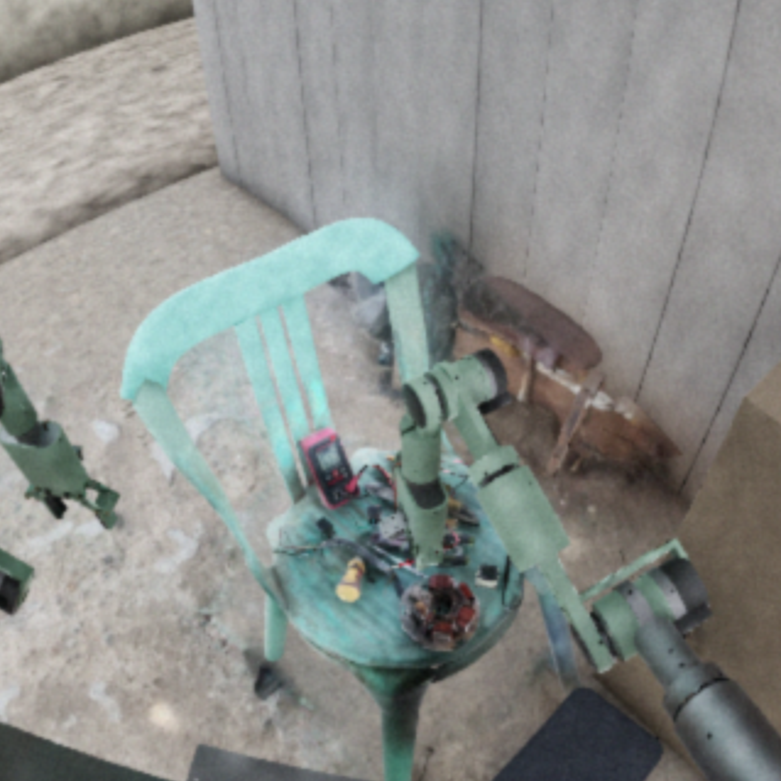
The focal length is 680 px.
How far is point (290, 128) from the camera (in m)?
2.167
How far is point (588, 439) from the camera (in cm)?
166.9
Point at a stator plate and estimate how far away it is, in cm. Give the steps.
Pixel: (437, 625)
Edges: (439, 573), (439, 651)
Size in the image = 651 − 573 = 78 px
Real size ≈ 11.4 cm
Distance from the camera = focal length × real size ÷ size in the image = 680 × 11.4 ÷ 78 = 99.4 cm
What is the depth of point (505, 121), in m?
1.426
